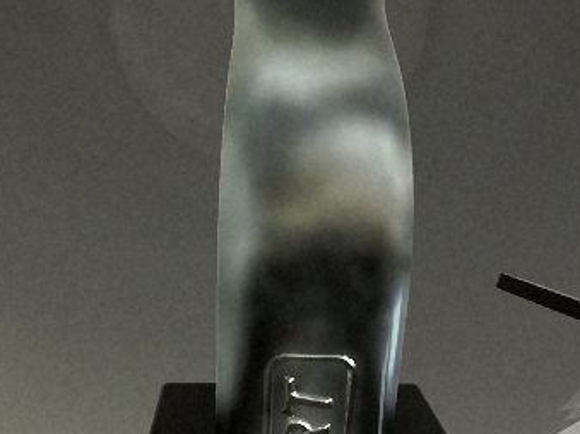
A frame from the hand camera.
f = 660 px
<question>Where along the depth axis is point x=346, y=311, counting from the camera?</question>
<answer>1.9 in.</answer>
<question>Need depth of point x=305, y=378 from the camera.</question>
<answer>2.0 in.</answer>
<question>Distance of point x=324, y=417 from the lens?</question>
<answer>2.1 in.</answer>
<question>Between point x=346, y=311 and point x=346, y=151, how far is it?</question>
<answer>0.5 in.</answer>
